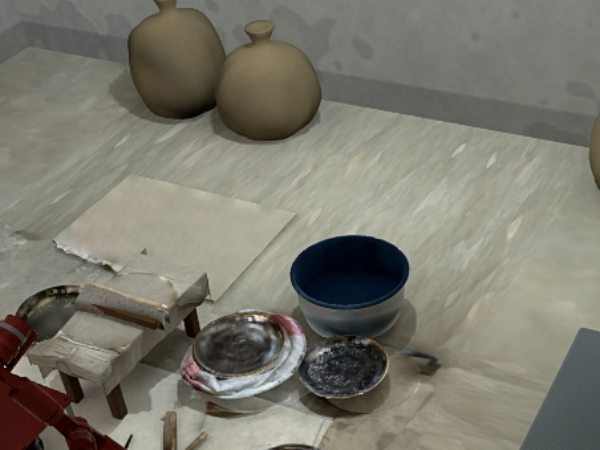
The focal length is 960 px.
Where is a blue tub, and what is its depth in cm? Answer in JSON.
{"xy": [363, 274], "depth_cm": 362.9}
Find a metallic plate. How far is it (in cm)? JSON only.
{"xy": [238, 335], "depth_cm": 338.0}
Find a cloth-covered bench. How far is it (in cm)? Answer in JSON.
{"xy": [154, 287], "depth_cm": 331.6}
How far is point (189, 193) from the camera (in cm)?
421.4
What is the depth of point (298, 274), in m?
3.470
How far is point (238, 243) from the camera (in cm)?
389.8
